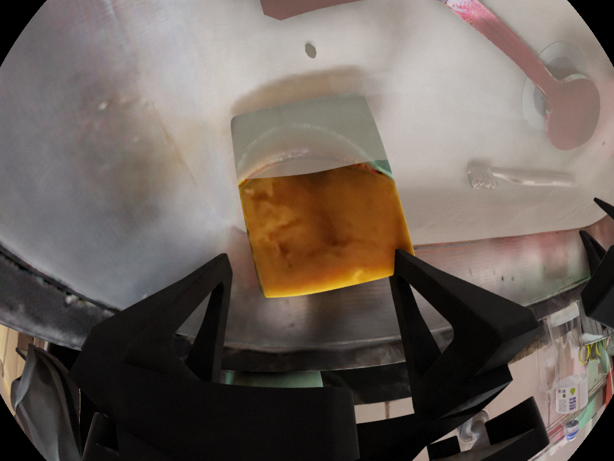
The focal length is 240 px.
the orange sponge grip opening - 7.5cm
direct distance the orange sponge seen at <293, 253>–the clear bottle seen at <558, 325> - 40.3cm
